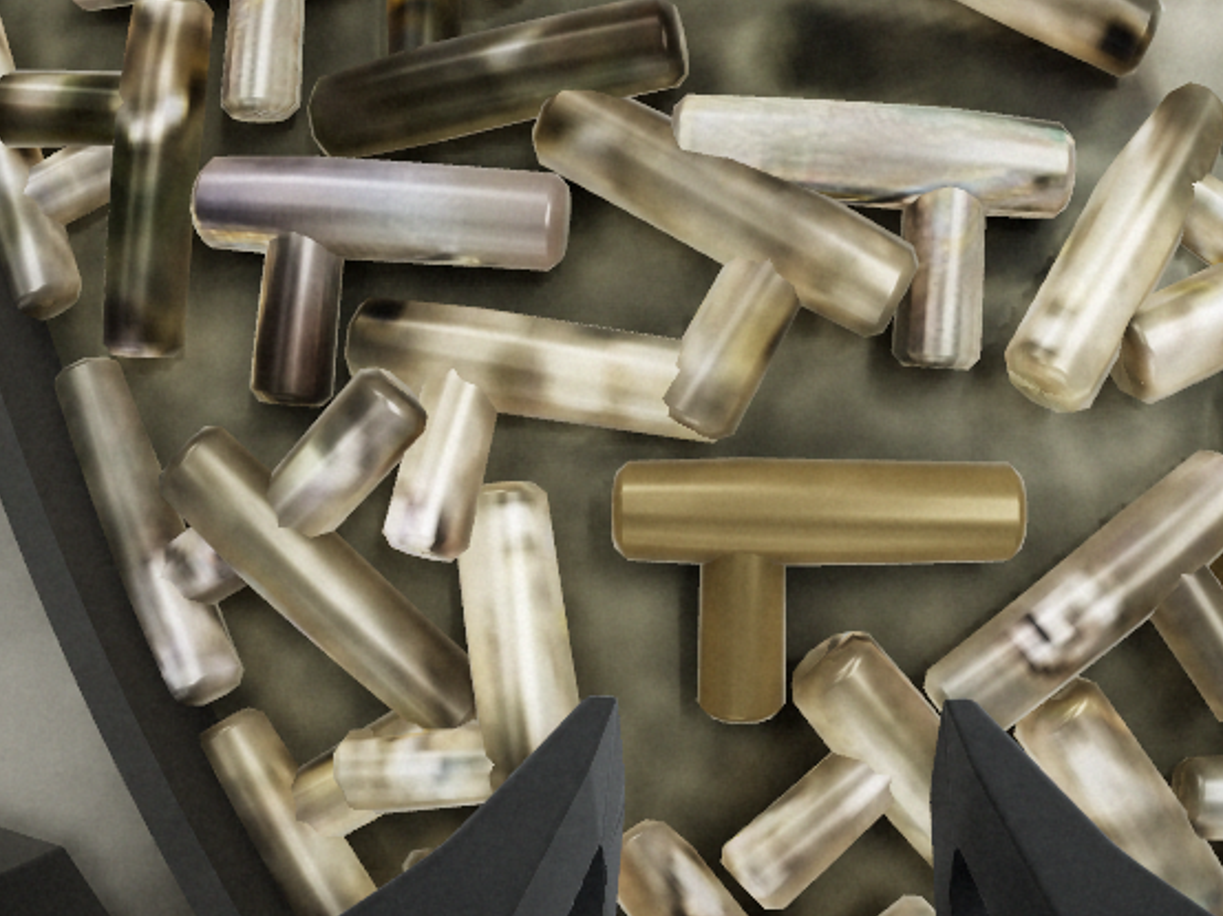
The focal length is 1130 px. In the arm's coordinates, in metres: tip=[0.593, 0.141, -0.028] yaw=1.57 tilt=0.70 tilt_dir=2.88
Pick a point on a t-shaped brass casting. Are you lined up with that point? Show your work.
T-shaped brass casting: pixel (784, 504)
Going straight down, the gripper lands at: (724, 722)
Offset right in the image ~ 0.004 m
Offset up in the image ~ 0.026 m
Image right, in the arm's axes = (cos(yaw), sin(yaw)) = (cos(1.57), sin(1.57)) = (0.001, 1.000)
Image up, in the arm's axes = (-sin(yaw), cos(yaw)) = (-1.000, 0.001)
Move = offset right * image right + offset up * image up = 0.004 * (0.001, 1.000) + 0.026 * (-1.000, 0.001) = (-0.026, 0.004) m
Target = tip + move = (0.593, 0.141) + (-0.026, 0.004) = (0.567, 0.145) m
Length of the move = sqrt((-0.026)**2 + 0.004**2) = 0.026 m
Lined up (within 0.02 m)? 0.026 >= 0.02, so no
